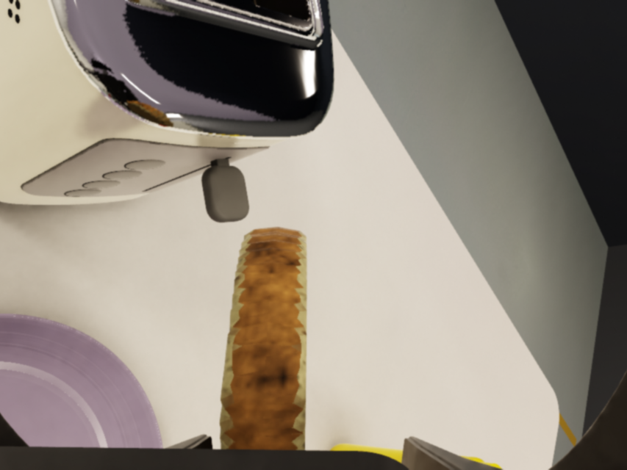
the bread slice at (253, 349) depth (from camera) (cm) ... 14.1
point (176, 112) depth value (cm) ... 21.7
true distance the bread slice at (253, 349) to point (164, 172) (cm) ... 17.4
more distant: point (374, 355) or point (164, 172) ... point (374, 355)
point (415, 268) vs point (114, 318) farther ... point (415, 268)
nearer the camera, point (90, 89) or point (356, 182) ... point (90, 89)
